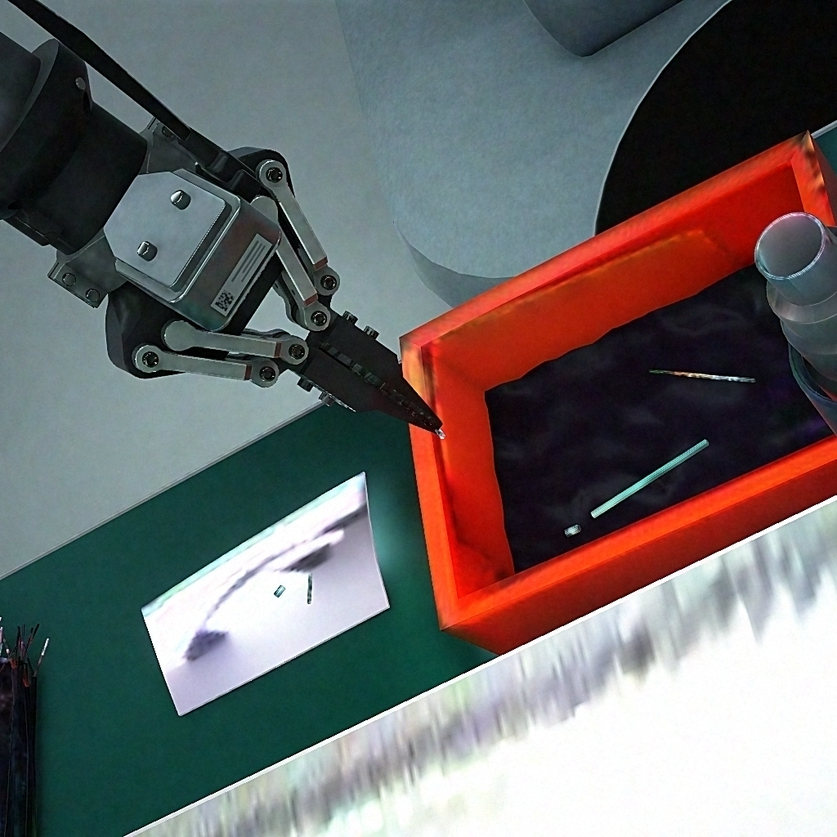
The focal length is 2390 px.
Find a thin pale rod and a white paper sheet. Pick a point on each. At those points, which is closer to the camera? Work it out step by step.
Thin pale rod: pixel (689, 453), depth ≈ 89.3 cm
White paper sheet: pixel (230, 638), depth ≈ 100.2 cm
Depths: 89.3 < 100.2
Answer: thin pale rod
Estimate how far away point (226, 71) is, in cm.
232.5
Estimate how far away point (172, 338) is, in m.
0.828
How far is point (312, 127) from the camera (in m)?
2.225
